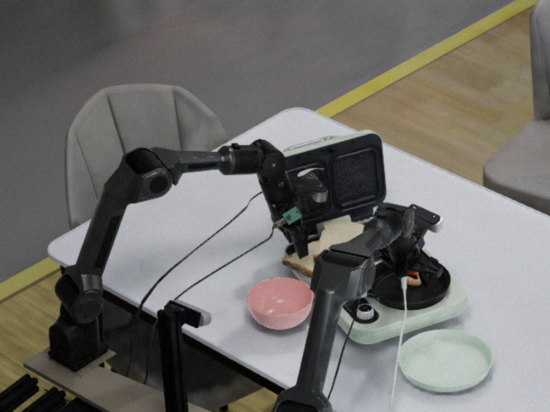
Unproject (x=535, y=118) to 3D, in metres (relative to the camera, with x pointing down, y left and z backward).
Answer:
(-0.217, -0.650, -5.560)

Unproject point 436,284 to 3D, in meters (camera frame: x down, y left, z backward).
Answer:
(0.155, -0.319, -4.389)

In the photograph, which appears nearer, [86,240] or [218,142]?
[86,240]

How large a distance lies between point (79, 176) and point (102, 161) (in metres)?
0.103

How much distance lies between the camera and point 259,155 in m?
4.260

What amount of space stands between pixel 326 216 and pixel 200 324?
0.630 m

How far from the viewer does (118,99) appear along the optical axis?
4.896m

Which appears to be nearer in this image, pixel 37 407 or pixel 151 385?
pixel 37 407

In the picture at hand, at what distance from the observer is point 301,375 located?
3.900 m

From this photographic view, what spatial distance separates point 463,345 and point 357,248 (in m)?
0.418

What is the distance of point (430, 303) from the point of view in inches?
169.71

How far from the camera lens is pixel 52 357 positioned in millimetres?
4315

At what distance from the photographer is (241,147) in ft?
13.965

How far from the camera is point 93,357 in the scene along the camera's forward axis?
14.105ft

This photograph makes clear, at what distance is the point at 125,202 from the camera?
164.01 inches

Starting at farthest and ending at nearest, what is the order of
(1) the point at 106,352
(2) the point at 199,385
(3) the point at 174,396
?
(2) the point at 199,385
(1) the point at 106,352
(3) the point at 174,396

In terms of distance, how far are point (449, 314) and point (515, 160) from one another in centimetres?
113.7
